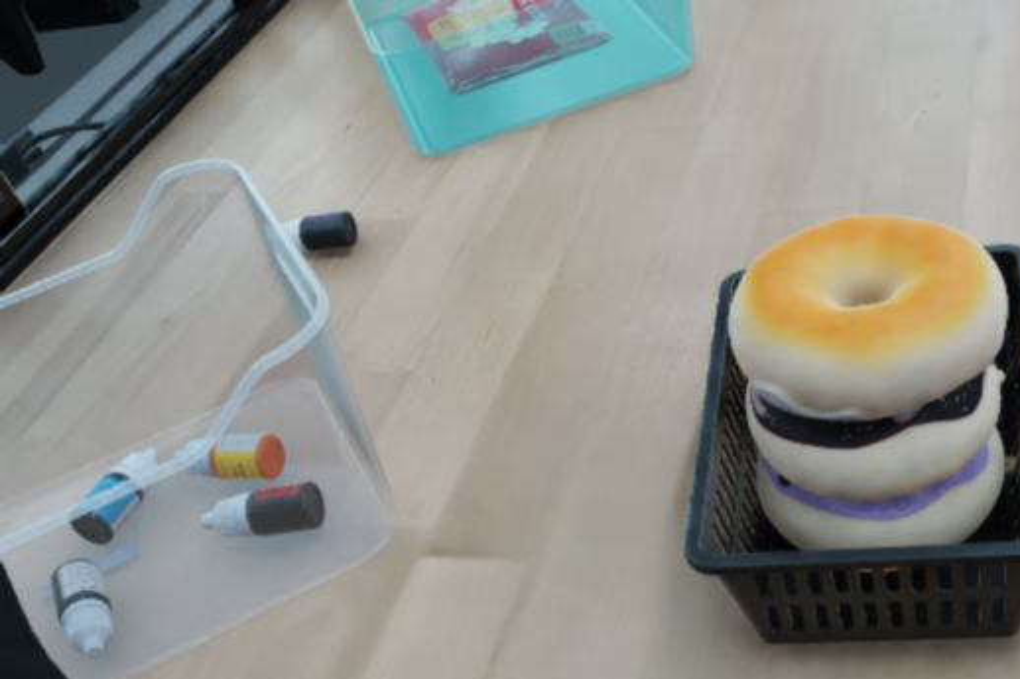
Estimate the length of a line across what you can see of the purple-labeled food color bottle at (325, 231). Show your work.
Actual size ≈ 2.8 cm
Opposite edges: (301, 235), (356, 227)
Size in pixels = √((356 − 301)² + (235 − 227)²) = 56 px
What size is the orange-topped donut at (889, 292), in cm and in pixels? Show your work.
Actual size ≈ 8.2 cm
Opposite edges: (732, 350), (1003, 282)
Size in pixels = √((1003 − 732)² + (350 − 282)²) = 279 px
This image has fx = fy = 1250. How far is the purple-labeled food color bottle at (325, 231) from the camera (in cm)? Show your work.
Depth = focal length × actual size ÷ size in pixels = 1250 × 2.8 ÷ 56 = 62.5 cm
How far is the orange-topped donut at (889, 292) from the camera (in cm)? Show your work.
Depth = focal length × actual size ÷ size in pixels = 1250 × 8.2 ÷ 279 = 36.7 cm
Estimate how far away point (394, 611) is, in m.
0.45
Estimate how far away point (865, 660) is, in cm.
39.4
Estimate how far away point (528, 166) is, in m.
0.69
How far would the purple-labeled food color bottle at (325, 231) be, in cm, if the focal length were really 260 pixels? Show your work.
Depth = focal length × actual size ÷ size in pixels = 260 × 2.8 ÷ 56 = 13.0 cm
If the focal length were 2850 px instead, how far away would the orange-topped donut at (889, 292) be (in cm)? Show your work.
Depth = focal length × actual size ÷ size in pixels = 2850 × 8.2 ÷ 279 = 83.8 cm
